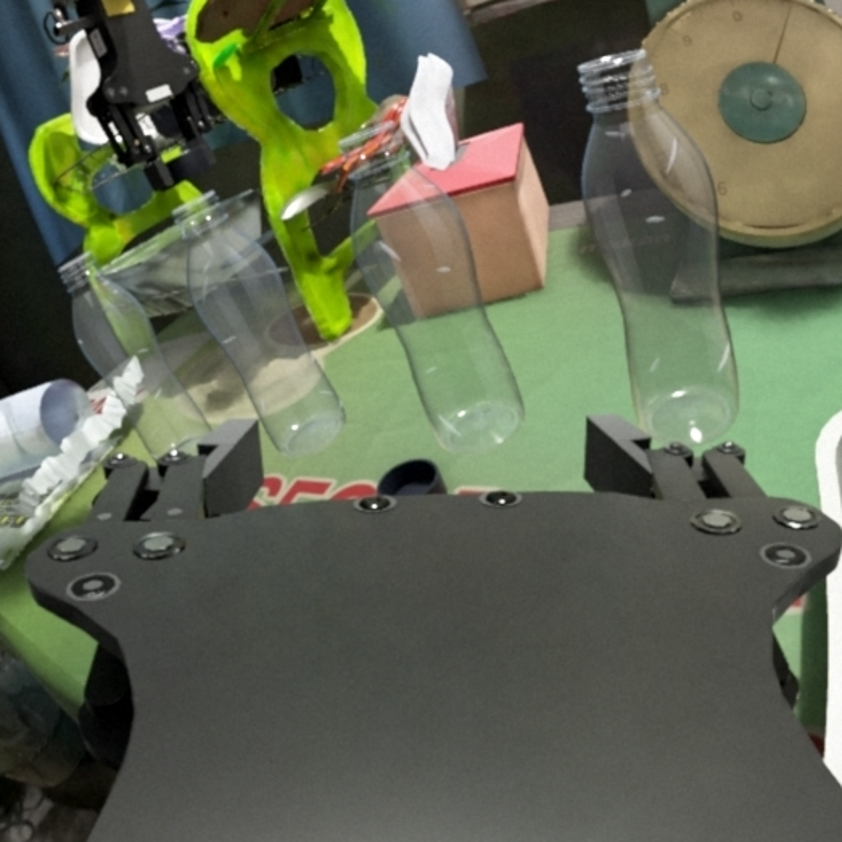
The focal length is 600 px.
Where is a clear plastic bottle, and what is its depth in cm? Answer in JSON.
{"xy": [245, 298], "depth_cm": 39.1}
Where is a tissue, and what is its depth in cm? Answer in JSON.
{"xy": [422, 119], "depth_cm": 59.6}
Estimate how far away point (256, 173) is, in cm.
117.7
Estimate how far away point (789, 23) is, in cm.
36.2
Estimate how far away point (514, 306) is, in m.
0.547
